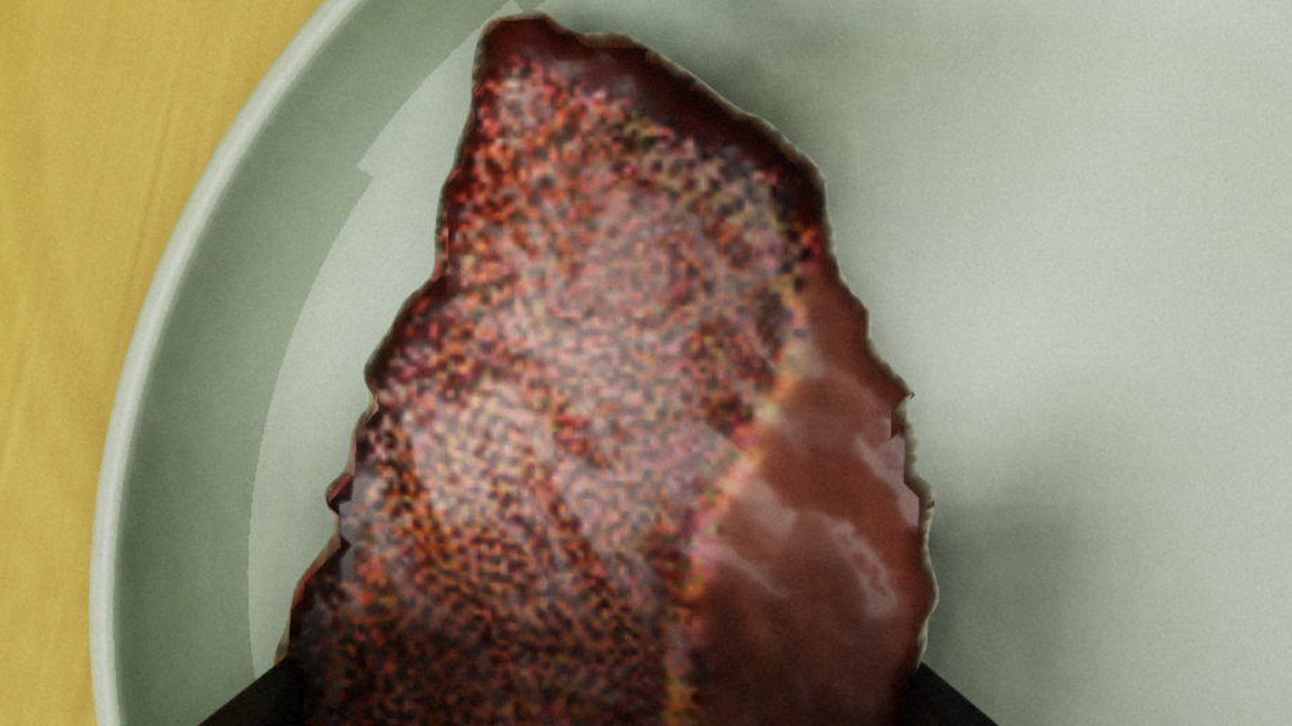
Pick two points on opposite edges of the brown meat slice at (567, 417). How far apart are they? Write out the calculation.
True size ≈ 5.8 cm
Endpoints: (366, 363), (932, 516)
Size in pixels = √((932 - 366)² + (516 - 363)²) = 586 px
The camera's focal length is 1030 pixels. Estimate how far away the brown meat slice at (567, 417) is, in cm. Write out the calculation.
Depth = focal length × true size / size in pixels = 1030 × 5.8 / 586 = 10.2 cm
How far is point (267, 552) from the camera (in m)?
0.137
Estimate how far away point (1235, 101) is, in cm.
12.7
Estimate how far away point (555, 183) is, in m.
0.099
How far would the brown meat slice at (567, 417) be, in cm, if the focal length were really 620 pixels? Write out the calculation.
Depth = focal length × true size / size in pixels = 620 × 5.8 / 586 = 6.1 cm
